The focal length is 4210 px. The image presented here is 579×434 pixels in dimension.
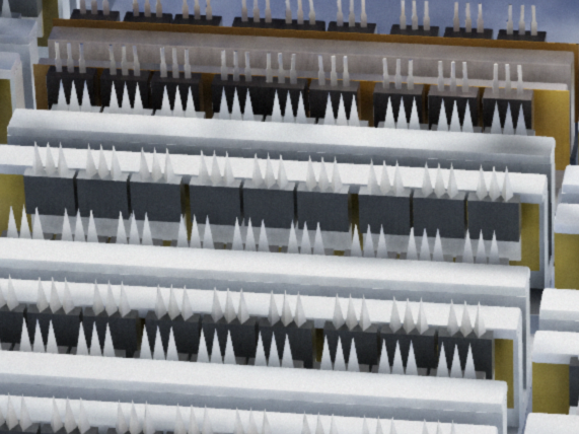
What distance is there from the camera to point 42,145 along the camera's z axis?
2.826ft

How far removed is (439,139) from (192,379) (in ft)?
0.317

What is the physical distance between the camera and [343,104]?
2.804 ft

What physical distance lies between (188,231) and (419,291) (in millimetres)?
65

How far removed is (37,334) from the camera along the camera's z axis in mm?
789

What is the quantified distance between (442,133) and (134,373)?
0.103m

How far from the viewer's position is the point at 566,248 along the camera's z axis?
0.826m

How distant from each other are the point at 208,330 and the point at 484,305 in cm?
5.4

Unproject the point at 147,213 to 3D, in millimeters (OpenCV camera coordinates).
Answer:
(-29, -1, 845)

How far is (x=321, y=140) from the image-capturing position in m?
0.851

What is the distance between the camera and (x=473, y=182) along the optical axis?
835 millimetres

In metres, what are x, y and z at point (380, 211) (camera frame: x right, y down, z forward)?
(0.018, -0.001, 0.835)

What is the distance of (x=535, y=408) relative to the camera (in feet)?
2.598

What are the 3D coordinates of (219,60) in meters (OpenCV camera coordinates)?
(-0.015, -0.033, 0.890)

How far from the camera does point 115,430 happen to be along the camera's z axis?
76.8 centimetres

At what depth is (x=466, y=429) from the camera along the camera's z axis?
76.3 centimetres

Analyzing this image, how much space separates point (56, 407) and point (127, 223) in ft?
0.299
